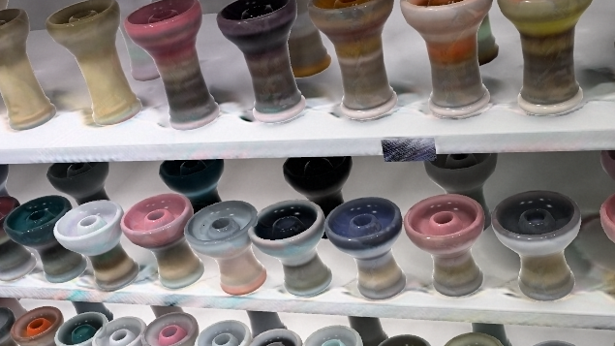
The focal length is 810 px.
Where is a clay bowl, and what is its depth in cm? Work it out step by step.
Location: (40, 216)
Edges: (33, 199), (56, 283)
Size in pixels = √((56 - 33)² + (283 - 199)²) = 87 px
Physical size ≈ 8.4 cm
Distance = focal length · physical size / size in pixels = 810 · 8.4 / 87 = 78.2 cm
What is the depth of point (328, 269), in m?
0.700
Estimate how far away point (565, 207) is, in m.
0.605
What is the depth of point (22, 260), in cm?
80.4
